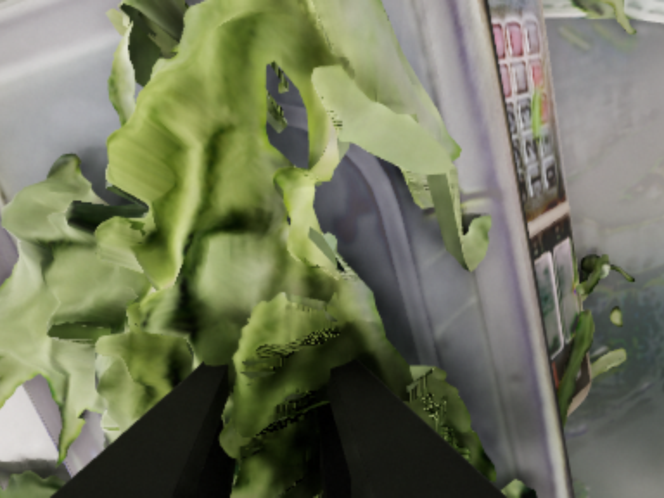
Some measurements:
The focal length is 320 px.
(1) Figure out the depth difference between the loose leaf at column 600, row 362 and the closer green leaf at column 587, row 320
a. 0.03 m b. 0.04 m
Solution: b. 0.04 m
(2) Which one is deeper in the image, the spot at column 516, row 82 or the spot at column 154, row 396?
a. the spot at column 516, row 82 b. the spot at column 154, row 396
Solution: a. the spot at column 516, row 82
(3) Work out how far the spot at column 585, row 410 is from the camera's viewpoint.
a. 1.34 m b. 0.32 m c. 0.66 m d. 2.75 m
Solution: b. 0.32 m
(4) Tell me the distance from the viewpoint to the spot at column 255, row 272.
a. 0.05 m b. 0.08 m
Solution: b. 0.08 m
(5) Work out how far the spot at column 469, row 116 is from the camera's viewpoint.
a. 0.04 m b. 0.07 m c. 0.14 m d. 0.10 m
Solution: c. 0.14 m
